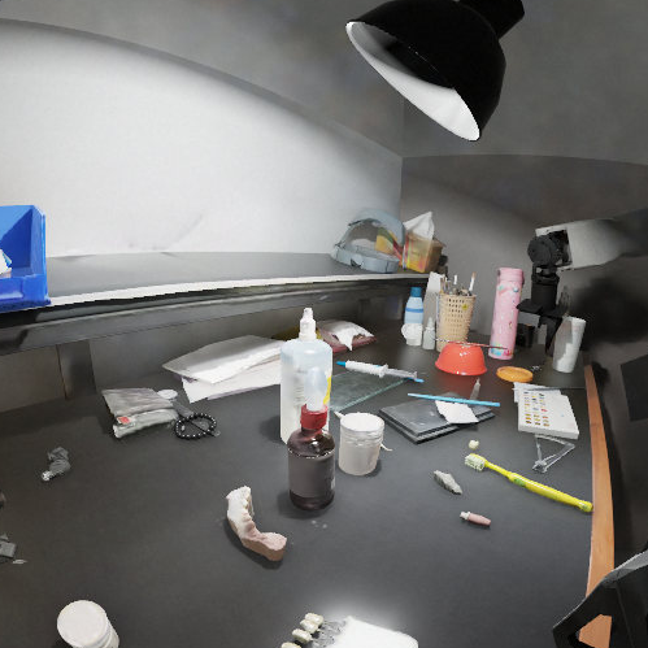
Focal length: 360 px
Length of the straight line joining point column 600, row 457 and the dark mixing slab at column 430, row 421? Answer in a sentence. They're about 242 mm apart.
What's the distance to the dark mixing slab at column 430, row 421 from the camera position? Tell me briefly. 451 mm, roughly.
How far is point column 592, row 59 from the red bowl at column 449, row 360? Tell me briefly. Roughly 1184 mm in a straight line.
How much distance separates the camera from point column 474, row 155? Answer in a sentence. It's 1091 mm away.
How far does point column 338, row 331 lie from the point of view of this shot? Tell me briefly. 836 mm.
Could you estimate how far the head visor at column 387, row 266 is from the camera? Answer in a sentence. That's 826 mm.
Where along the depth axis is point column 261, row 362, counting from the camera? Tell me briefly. Roughly 650 mm.
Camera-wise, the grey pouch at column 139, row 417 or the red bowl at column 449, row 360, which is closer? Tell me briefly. Looks like the grey pouch.
